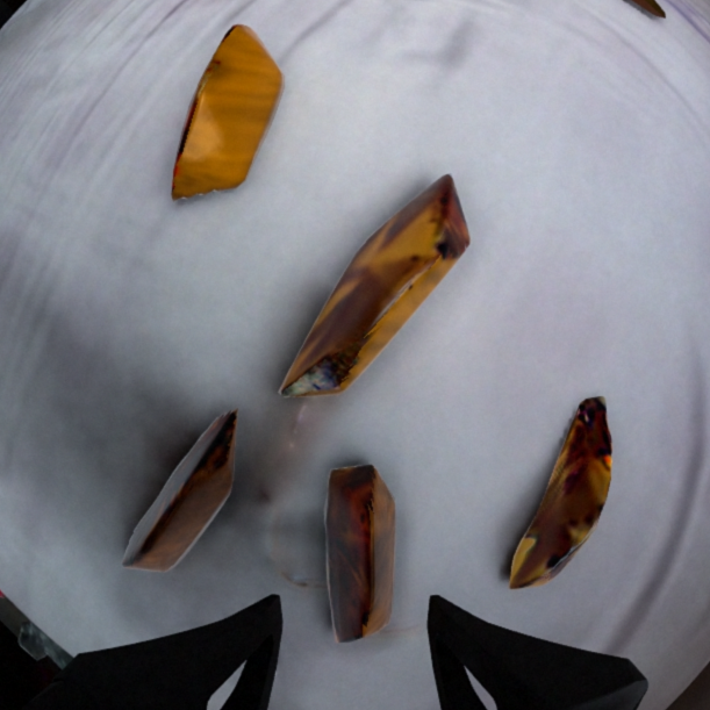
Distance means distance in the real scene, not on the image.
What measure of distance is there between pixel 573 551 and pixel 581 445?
0.042m

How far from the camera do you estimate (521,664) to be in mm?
43

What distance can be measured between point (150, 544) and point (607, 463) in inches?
6.65

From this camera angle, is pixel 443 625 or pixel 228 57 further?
pixel 228 57

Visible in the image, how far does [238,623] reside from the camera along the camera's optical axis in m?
0.068

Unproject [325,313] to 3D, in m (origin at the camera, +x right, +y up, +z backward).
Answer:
(-0.010, 0.014, -0.124)

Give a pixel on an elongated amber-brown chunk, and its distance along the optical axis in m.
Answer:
[370, 518], 0.100 m

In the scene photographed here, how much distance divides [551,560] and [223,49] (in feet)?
0.743

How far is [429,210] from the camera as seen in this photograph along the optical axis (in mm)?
110

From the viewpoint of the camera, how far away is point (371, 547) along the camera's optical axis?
0.322 feet

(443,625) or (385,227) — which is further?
(385,227)

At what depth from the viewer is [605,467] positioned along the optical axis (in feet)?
0.372

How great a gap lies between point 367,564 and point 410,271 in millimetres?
88

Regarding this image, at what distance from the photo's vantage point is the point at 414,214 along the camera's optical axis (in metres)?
0.114

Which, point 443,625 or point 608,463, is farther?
point 608,463

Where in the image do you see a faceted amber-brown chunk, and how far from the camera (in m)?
[239, 101], 0.111 m

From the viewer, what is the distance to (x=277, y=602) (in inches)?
3.72

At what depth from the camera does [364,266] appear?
116 millimetres

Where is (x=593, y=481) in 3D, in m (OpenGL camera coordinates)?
(0.090, -0.048, -0.113)
